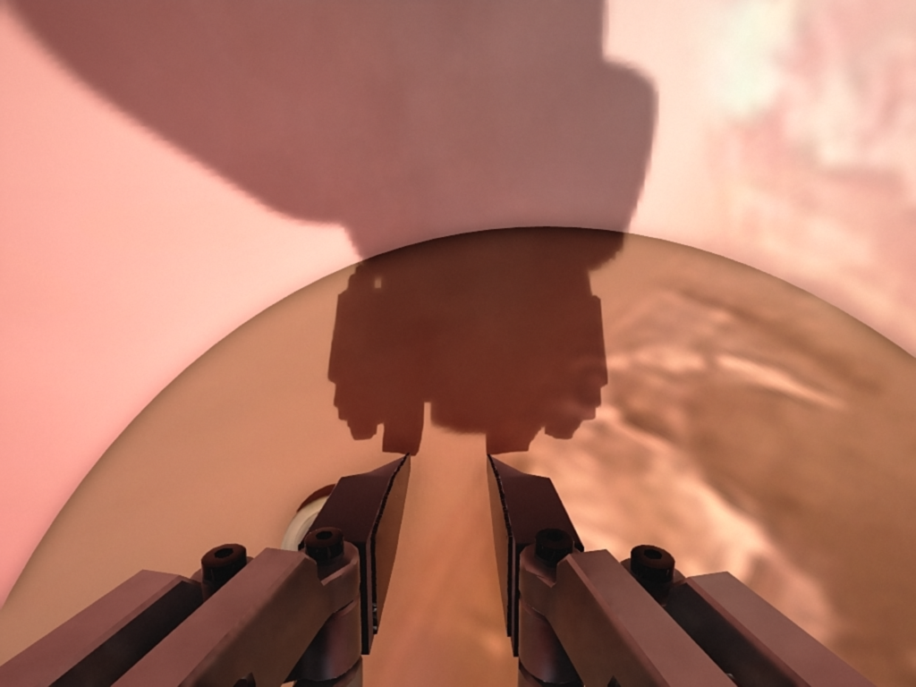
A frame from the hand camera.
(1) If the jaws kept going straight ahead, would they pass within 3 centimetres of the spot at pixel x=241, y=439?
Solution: No.
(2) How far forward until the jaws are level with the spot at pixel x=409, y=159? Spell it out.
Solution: Two centimetres.
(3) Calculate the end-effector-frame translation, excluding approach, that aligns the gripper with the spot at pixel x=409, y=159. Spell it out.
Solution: Left: one centimetre, up: nine centimetres.
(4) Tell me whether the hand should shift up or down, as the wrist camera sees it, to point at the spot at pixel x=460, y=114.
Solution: Up.
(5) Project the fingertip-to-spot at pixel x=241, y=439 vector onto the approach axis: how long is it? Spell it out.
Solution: One centimetre.
